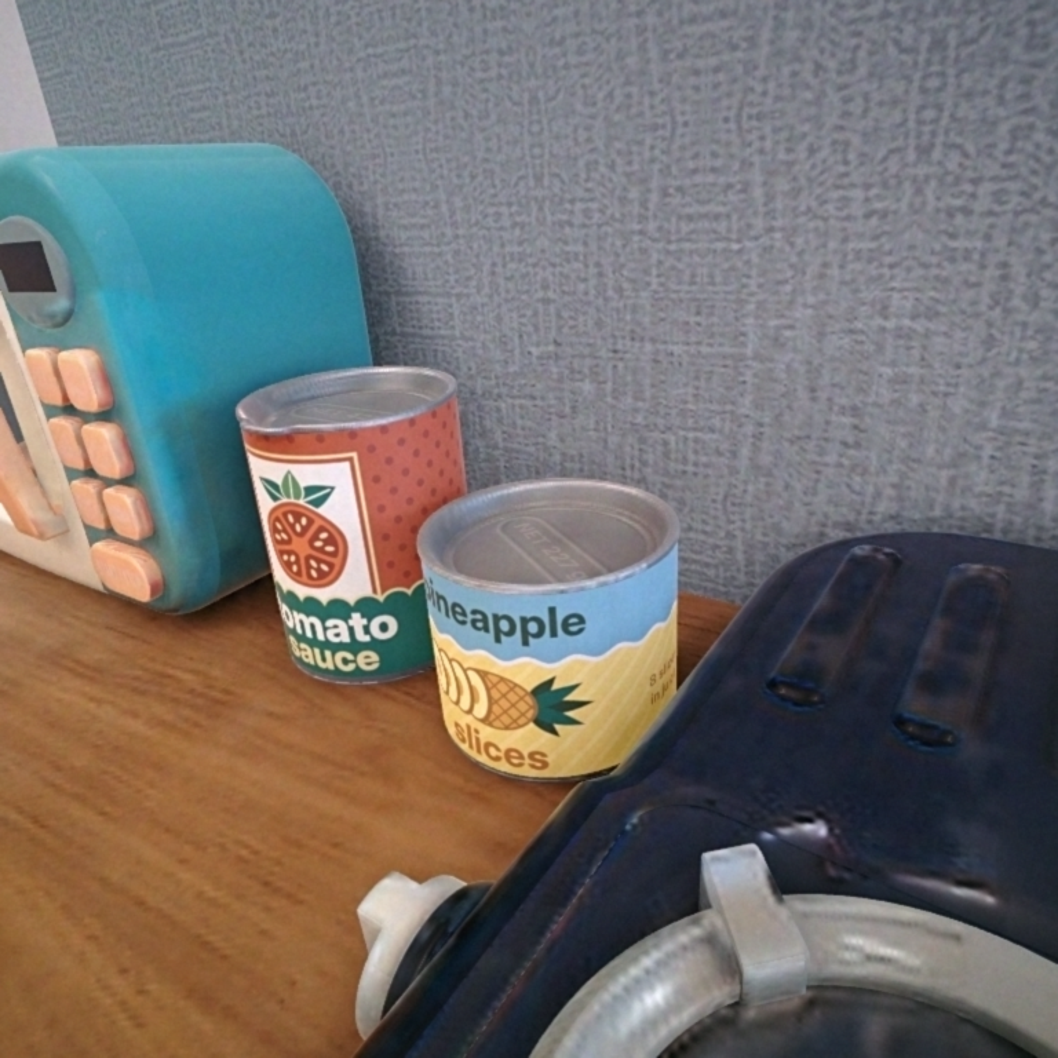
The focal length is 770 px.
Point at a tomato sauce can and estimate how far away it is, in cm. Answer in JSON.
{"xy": [379, 485], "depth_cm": 21.2}
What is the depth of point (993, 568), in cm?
18.7
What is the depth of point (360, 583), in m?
0.222
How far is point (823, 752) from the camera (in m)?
0.134
